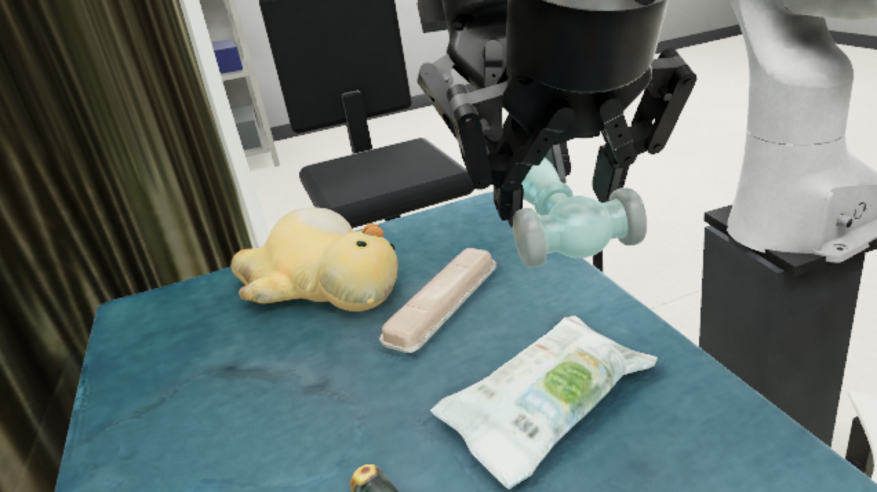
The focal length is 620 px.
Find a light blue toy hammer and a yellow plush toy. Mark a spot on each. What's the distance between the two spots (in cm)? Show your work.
Light blue toy hammer: at (570, 232), depth ≈ 35.1 cm
Yellow plush toy: at (342, 257), depth ≈ 73.6 cm
Offset in the image plane ≈ 22.7 cm
Depth offset = 73.6 - 35.1 = 38.5 cm
Total distance = √(offset in the image plane² + depth offset²) = √(22.7² + 38.5²) = 44.7 cm
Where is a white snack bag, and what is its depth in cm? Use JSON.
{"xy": [516, 433], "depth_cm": 53.3}
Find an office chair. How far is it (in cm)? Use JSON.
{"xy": [320, 83], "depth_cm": 192.5}
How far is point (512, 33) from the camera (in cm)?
29.7
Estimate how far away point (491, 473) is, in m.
0.513
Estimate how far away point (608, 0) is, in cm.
24.9
